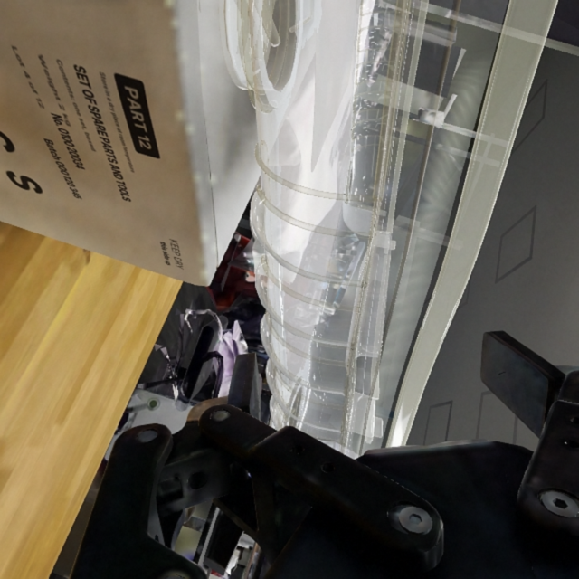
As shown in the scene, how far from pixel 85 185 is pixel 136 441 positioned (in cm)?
9.4

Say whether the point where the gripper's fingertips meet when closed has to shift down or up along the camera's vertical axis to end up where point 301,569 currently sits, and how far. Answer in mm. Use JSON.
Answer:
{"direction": "down", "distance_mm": 23}

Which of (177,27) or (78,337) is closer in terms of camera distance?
(177,27)

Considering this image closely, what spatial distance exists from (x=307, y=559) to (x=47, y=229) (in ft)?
0.601

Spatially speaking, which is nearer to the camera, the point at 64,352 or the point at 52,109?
the point at 52,109

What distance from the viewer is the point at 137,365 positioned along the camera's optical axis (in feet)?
1.555

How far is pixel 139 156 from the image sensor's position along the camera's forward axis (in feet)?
0.411

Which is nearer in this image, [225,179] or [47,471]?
[225,179]

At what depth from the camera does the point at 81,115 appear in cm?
11.7

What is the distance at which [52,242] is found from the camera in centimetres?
25.2

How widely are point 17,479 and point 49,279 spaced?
15.4 cm

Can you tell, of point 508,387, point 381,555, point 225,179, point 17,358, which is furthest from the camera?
point 17,358

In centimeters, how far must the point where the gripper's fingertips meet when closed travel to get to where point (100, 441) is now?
37.4

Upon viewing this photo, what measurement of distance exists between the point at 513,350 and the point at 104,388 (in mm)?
372

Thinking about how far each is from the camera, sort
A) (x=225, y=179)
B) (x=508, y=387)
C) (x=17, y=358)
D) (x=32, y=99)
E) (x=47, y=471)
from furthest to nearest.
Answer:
(x=47, y=471), (x=17, y=358), (x=225, y=179), (x=508, y=387), (x=32, y=99)

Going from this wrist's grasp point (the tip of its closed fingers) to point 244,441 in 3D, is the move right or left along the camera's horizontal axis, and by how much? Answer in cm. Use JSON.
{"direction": "left", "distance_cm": 4.1}

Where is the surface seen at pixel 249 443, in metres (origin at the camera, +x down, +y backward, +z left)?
(0.037, -0.099, 0.010)

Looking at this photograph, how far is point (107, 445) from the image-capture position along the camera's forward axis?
1.502 feet

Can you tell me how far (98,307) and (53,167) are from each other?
213mm

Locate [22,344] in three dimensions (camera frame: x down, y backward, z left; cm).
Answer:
(3.4, -25.4, 16.4)

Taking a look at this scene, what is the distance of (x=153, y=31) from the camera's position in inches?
3.47

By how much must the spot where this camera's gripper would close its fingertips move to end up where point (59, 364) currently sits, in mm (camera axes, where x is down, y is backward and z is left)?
(30, -133, 199)

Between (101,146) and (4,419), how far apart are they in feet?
0.724

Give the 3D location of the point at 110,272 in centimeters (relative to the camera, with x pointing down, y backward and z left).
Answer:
(-1.4, -33.9, 14.6)

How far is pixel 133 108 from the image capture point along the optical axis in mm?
108

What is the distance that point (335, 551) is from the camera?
73 millimetres

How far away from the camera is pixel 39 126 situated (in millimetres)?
127
